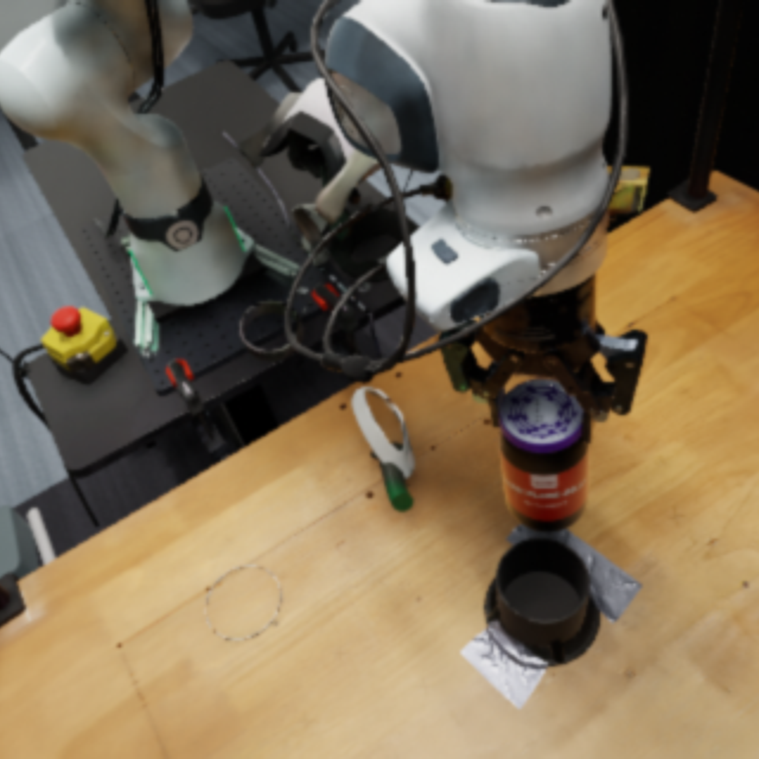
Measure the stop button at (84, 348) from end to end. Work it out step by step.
Real size: about 10.4 cm
Edge pixels: (54, 312), (104, 372)
Size in the image = sqrt((104 - 54)^2 + (372 - 312)^2) = 78 px
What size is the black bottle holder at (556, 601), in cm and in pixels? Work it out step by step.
Real size: about 16.6 cm
Edge pixels: (486, 680), (588, 544)
Size in the image = sqrt((588 - 486)^2 + (680 - 544)^2) = 170 px
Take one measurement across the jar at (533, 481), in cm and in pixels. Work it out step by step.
Real size: about 6.7 cm
Edge pixels: (503, 481), (588, 481)
Size in the image = 588 - 503 = 85 px
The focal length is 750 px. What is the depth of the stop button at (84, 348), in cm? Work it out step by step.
Depth = focal length * real size / size in the image = 750 * 10.4 / 78 = 100.0 cm
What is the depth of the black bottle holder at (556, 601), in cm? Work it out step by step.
Depth = focal length * real size / size in the image = 750 * 16.6 / 170 = 73.2 cm
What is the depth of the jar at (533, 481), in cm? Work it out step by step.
Depth = focal length * real size / size in the image = 750 * 6.7 / 85 = 59.1 cm
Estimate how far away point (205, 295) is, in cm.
105.0
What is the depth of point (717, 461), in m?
0.769
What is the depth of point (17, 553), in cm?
177.0
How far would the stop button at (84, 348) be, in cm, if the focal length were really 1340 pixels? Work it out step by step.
Depth = focal length * real size / size in the image = 1340 * 10.4 / 78 = 178.7 cm
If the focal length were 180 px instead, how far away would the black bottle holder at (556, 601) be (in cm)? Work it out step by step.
Depth = focal length * real size / size in the image = 180 * 16.6 / 170 = 17.6 cm
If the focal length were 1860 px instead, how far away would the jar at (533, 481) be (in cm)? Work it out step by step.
Depth = focal length * real size / size in the image = 1860 * 6.7 / 85 = 146.6 cm
